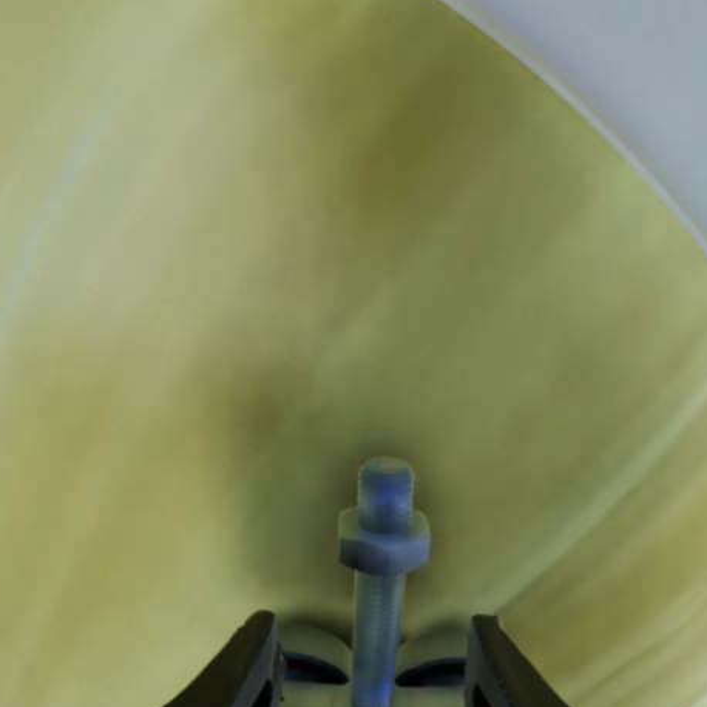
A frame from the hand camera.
Calculate the distance from pixel [533, 397] to pixel [111, 173]. In m, please. Number only.
0.110
Need depth of pixel [533, 397] from the camera. In m, please. Number only.
0.104
depth of pixel [31, 144]
In m, please. Number only.
0.094
Give the depth of pixel [87, 451] relative to the camera. In m, please. Number only.
0.115
